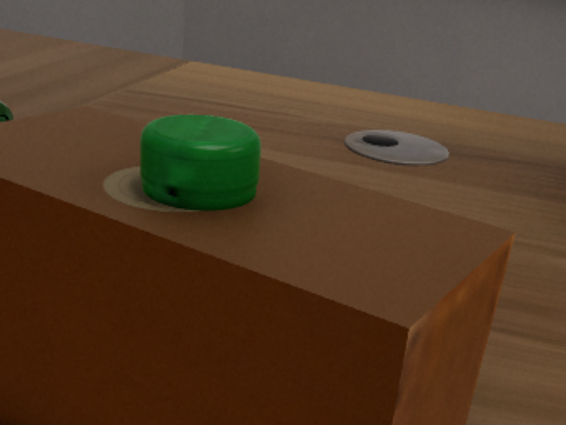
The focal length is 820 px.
Looking at this photo, is the spot at [473, 299] farther from the camera than the spot at [205, 55]? -> nope
Looking at this photo, is the spot at [140, 285] farther from the camera than the spot at [546, 295]? -> nope
Looking at this photo, is the spot at [25, 395] farther from the camera than the spot at [440, 357]? -> yep
How far away from the viewer does the spot at [227, 290] sit (centimeters)? No need to be exact. Don't use digits. -> eighteen centimetres
